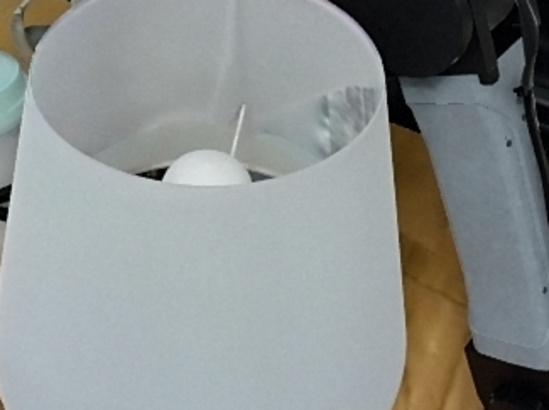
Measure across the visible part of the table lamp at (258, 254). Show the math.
Actual span ≈ 17.1 cm
Edges: (2, 254), (400, 254)
Span in the image = 400 - 2 = 398 px
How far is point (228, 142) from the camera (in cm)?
46.1
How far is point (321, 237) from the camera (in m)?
0.264
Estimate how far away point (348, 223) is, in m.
0.272
